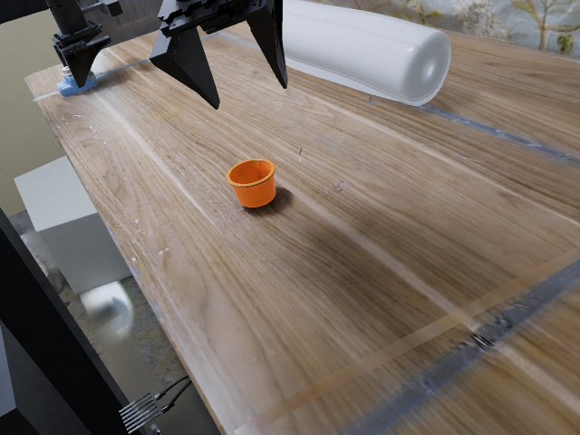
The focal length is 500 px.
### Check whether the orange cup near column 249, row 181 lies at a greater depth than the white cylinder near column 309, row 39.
no

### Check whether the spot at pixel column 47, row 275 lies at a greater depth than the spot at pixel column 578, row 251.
yes

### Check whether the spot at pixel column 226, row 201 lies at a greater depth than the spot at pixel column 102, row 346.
no

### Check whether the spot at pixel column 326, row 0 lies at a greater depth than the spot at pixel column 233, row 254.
yes

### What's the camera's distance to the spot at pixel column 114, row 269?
about 190.6 cm

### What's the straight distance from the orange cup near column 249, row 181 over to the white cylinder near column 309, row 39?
about 34.8 cm

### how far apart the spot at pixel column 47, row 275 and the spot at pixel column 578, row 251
about 203.5 cm

